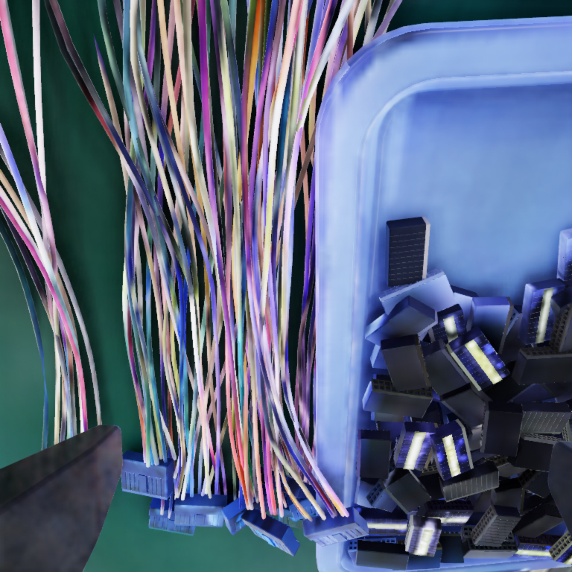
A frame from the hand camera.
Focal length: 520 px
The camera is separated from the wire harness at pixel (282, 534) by 8.0 in.
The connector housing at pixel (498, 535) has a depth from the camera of 8.7 in.
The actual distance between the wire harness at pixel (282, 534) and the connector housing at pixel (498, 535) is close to 3.7 in.
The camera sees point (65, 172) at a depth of 5.6 in.
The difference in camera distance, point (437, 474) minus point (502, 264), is 1.6 in.
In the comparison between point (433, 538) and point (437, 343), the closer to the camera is point (437, 343).
